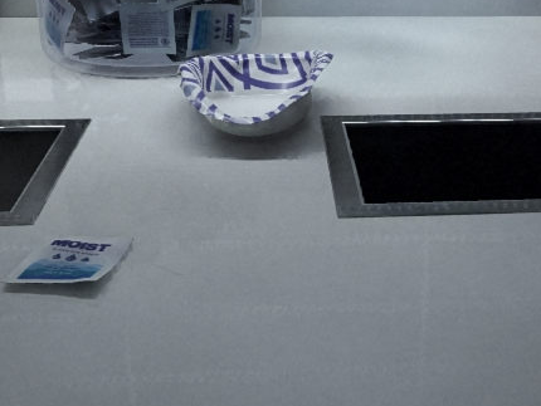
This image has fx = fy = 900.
> Please give distance of the blue white wipe packet @ (68, 250) from the patterned paper bowl @ (227, 84). Answer in inches.
about 11.6 inches
> Please give distance of the spot at pixel (486, 195) from the spot at pixel (503, 116). Answer in inches.
about 2.7 inches
> Please give distance of the spot at pixel (268, 161) from the spot at pixel (325, 293). Answer in inches.
about 7.3 inches
